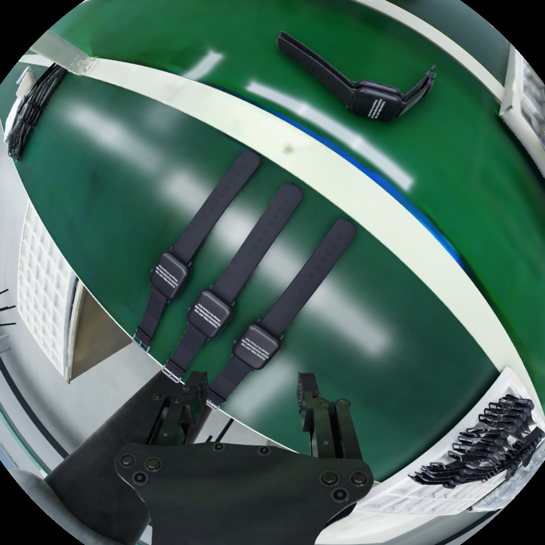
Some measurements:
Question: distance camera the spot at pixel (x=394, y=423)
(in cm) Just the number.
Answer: 20.6

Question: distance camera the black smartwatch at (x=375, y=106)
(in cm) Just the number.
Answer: 14.6

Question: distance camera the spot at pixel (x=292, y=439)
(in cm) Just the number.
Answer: 22.4

